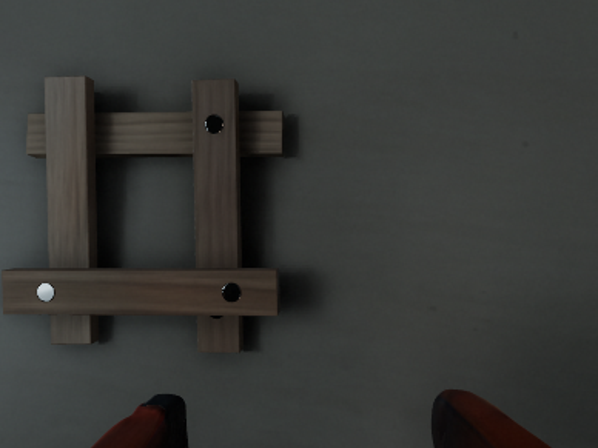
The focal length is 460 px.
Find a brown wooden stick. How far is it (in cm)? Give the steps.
Location: (145, 290)
Edge pixels: (3, 291), (278, 291)
Apparent size = 278 - 3 = 275 px
Real size ≈ 10.9 cm
Distance = focal length × real size / apparent size = 460 × 10.9 / 275 = 18.2 cm
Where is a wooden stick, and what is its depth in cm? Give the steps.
Location: (211, 171)
Edge pixels: (214, 78), (219, 267)
Apparent size = √((219 - 214)² + (267 - 78)²) = 189 px
Real size ≈ 7.4 cm
Distance = focal length × real size / apparent size = 460 × 7.4 / 189 = 18.0 cm
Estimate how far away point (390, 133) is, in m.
0.194
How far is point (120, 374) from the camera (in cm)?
19.6
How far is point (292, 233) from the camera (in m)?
0.194
